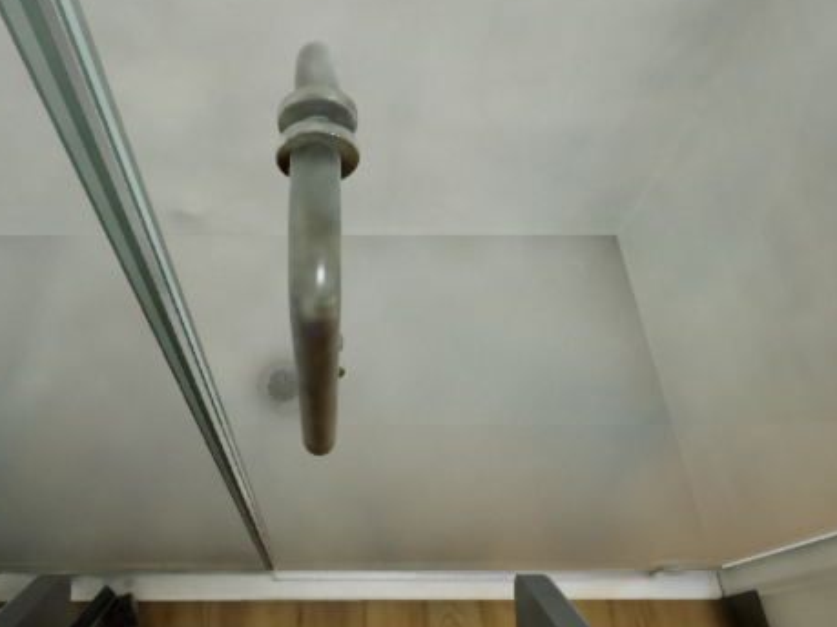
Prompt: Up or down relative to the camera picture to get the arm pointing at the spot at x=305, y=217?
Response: up

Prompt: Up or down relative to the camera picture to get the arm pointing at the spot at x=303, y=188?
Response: up

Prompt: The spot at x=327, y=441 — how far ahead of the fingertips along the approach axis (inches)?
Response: 8.0 inches

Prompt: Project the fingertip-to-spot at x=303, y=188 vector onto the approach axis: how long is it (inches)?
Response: 2.8 inches

